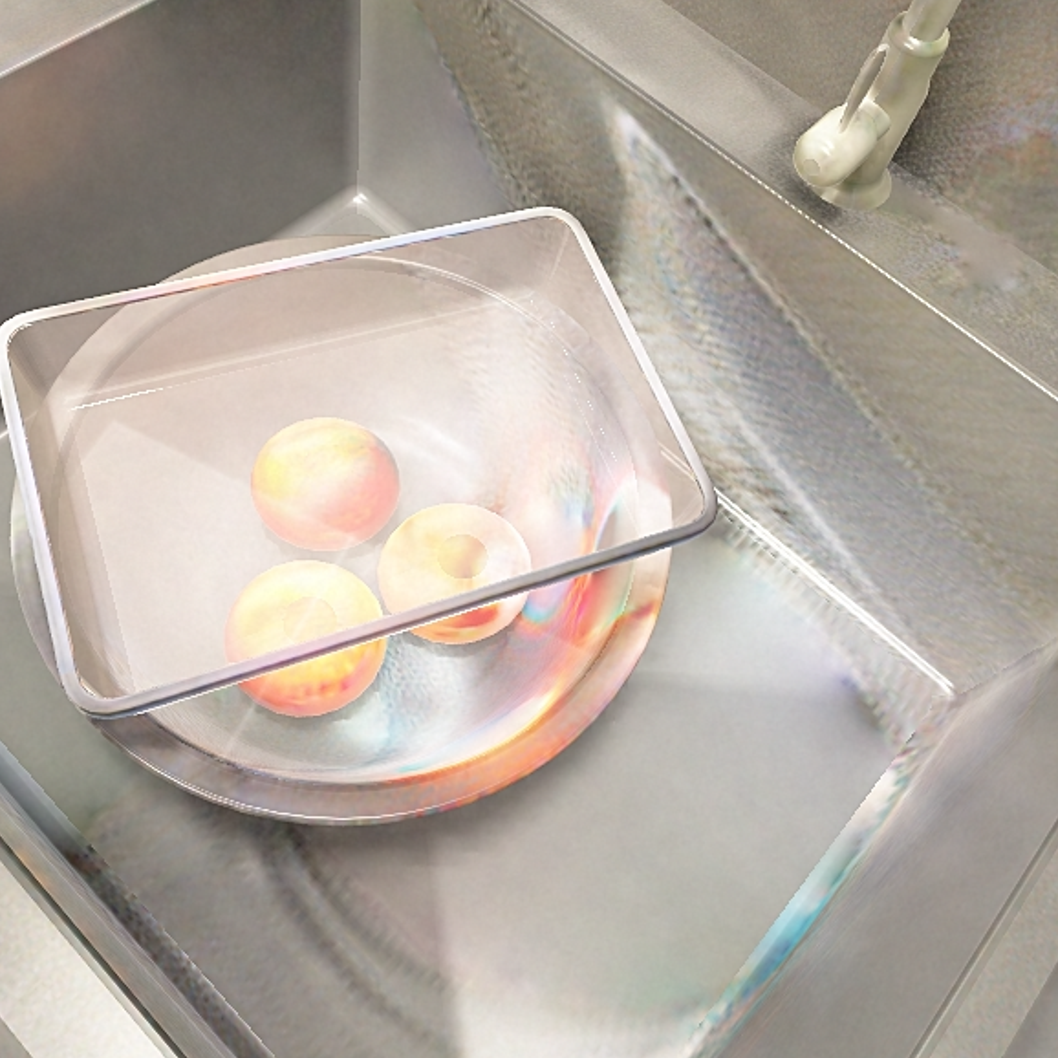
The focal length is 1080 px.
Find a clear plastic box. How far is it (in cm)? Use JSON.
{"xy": [482, 432], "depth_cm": 55.4}
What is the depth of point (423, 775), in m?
0.47
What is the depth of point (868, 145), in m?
0.45
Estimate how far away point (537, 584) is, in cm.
46.0
